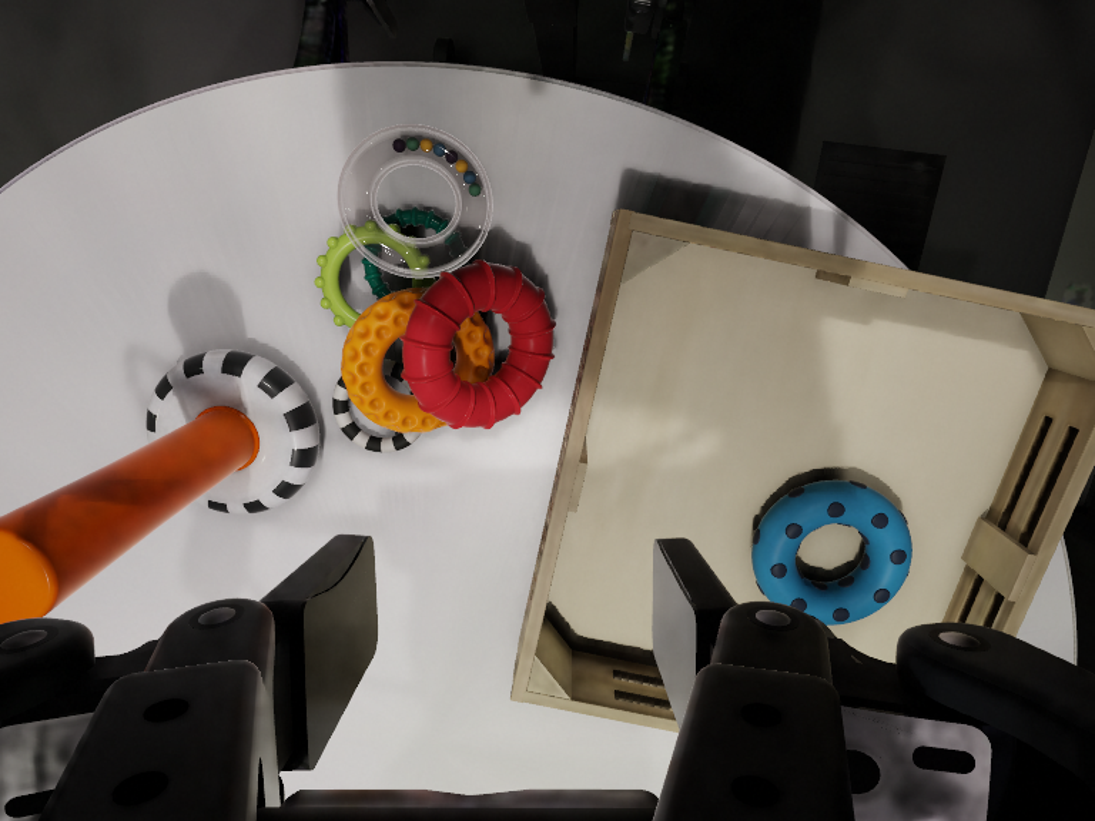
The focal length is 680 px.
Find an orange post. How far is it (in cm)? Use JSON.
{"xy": [247, 425], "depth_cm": 40.6}
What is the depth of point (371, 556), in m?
0.122
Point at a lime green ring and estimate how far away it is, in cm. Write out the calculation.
Location: (324, 261)
Opposite edges: (333, 236), (338, 326)
Apparent span = sqrt((338 - 333)^2 + (326 - 236)^2) = 90 px
True span ≈ 5.0 cm
Distance = focal length * true span / apparent span = 680 * 5.0 / 90 = 37.8 cm
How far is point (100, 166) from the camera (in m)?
0.396
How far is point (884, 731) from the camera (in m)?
0.070
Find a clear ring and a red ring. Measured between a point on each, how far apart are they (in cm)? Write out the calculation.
Clear ring: pixel (409, 252), depth ≈ 35.7 cm
Red ring: pixel (428, 331), depth ≈ 34.4 cm
Gap across the image ≈ 4.5 cm
Depth gap = 35.7 - 34.4 = 1.3 cm
Distance = sqrt(gap across the image^2 + depth gap^2) = sqrt(4.5^2 + 1.3^2) = 4.7 cm
